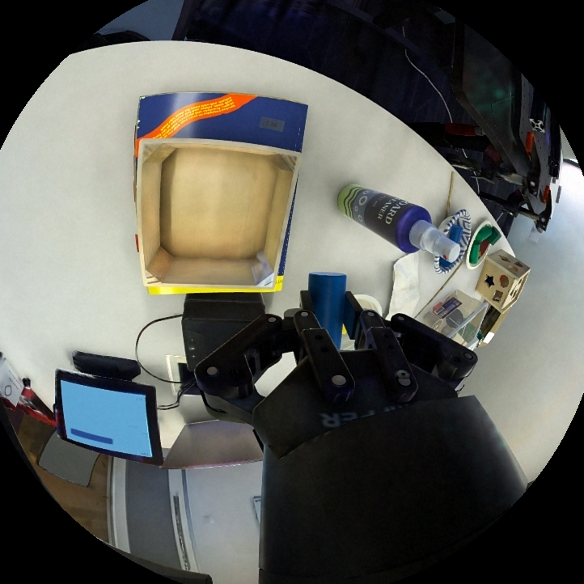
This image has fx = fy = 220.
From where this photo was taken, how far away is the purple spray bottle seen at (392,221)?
I'd estimate 188 millimeters.
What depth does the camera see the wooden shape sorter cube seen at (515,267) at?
I'd say 427 millimeters.
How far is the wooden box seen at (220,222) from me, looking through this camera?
Maybe 220 millimeters.
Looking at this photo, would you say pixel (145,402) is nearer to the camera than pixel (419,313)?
yes
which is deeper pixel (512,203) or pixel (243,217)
Pixel (512,203), by depth.
